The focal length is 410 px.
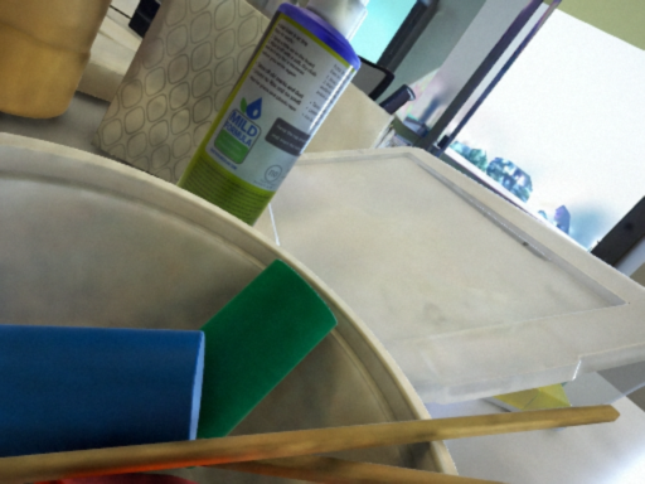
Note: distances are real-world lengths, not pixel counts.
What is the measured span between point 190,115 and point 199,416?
0.220 m

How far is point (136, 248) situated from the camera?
0.138 metres

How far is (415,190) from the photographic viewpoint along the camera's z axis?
0.358 m

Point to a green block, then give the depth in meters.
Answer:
[256, 324], 0.118 meters

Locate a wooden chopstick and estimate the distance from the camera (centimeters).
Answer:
[154, 460], 7.8 centimeters

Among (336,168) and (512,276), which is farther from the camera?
(336,168)

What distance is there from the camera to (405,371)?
164 millimetres

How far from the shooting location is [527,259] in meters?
0.252

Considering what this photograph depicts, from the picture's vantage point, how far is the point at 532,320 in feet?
0.626

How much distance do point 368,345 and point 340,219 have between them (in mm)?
177

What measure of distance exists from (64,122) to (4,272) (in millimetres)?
204

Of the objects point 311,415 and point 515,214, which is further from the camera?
point 515,214

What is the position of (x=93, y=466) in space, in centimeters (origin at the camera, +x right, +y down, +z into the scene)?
(-4.1, 4.0, 7.4)

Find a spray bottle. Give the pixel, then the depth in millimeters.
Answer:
(243, 159), 211 millimeters

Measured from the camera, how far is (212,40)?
0.259m

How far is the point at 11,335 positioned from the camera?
0.086 m

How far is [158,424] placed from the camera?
8.3 centimetres

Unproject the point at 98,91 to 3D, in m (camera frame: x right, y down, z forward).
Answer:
(-0.189, -0.127, 0.347)

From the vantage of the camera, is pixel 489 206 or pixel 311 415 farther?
pixel 489 206

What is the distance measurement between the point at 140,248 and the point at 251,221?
0.330 ft
